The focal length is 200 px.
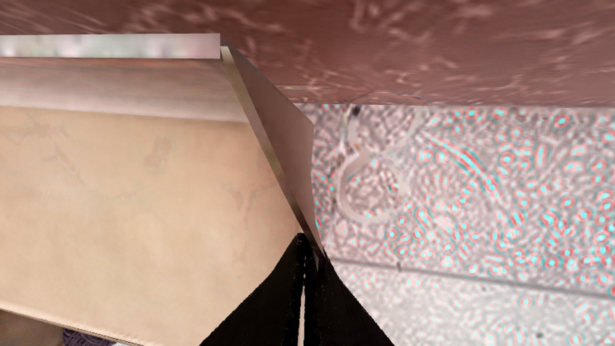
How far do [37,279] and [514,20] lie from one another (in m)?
0.392

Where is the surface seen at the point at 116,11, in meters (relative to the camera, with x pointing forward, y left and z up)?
(0.104, 0.097, 0.082)

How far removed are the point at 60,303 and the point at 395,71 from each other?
1.153 feet

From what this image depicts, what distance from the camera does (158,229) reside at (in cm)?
15.8

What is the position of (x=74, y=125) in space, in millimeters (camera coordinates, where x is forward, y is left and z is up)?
(157, 179, 37)

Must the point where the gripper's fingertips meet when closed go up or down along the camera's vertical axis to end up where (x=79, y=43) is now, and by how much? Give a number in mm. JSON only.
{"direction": "up", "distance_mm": 52}

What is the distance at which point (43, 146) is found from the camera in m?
0.165

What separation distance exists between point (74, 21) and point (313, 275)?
7.23 inches

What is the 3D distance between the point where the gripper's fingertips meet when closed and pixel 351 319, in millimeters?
54

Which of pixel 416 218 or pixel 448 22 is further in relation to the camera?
pixel 416 218

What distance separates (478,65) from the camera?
0.135 m

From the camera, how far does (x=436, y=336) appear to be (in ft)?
0.827

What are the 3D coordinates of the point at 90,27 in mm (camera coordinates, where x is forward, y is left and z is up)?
(119, 127, 85)

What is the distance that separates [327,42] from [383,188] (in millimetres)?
177

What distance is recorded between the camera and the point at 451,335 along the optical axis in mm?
249

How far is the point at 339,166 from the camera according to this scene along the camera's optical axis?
25.1 centimetres

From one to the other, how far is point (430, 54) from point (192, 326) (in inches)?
10.33

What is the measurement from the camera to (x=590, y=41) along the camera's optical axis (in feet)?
0.340

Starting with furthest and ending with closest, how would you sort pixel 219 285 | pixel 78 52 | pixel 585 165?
pixel 585 165, pixel 219 285, pixel 78 52

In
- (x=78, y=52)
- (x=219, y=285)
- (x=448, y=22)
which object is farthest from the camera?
(x=219, y=285)

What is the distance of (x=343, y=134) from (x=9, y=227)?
332 millimetres

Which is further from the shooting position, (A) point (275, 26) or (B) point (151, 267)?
(B) point (151, 267)

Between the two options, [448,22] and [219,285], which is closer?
[448,22]

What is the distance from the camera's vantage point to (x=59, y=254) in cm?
17.8

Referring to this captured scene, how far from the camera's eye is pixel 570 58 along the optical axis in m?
0.120

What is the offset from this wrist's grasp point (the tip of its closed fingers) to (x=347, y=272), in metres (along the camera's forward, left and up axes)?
(0.166, -0.052, -0.095)

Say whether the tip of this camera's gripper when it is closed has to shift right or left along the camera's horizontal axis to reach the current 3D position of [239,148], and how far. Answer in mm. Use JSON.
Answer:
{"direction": "left", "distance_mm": 45}
